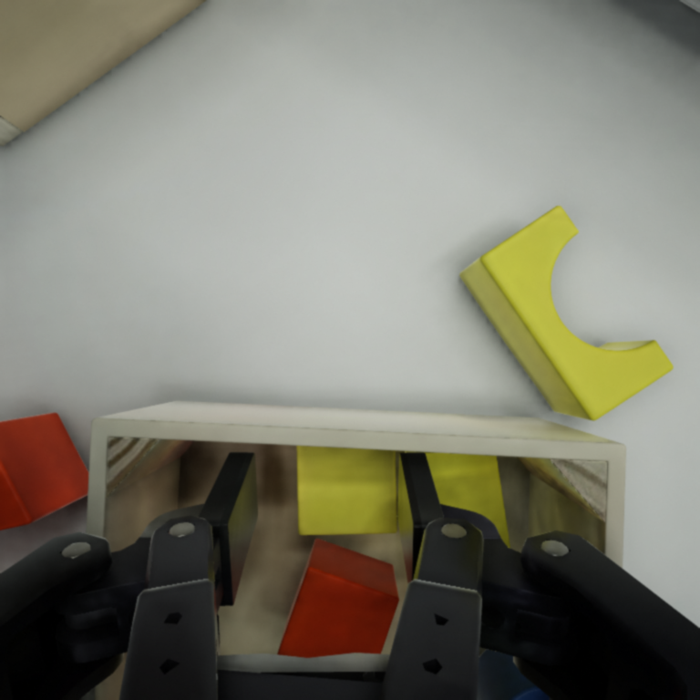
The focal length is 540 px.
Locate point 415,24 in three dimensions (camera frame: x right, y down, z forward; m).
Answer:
(0.024, -0.119, 0.197)

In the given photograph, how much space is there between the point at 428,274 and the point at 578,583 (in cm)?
12.2

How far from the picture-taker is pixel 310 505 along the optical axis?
160mm

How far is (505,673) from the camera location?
0.169m

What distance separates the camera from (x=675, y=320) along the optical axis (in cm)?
19.2

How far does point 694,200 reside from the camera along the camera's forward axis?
19.3 centimetres

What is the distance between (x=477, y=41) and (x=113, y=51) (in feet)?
0.430

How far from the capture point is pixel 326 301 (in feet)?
0.638

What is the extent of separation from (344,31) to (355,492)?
0.538ft

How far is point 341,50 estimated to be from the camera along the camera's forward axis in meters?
0.197

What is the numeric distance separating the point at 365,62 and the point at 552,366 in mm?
128

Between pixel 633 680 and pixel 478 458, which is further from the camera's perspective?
pixel 478 458

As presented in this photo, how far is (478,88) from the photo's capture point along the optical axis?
0.195 metres

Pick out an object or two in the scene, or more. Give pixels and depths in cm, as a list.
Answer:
- yellow arch block (568, 381): 16.1 cm

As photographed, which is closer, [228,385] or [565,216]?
[565,216]

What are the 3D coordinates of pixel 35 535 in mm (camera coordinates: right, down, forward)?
(-114, 67, 195)

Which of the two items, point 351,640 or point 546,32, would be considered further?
point 546,32

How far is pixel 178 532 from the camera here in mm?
107
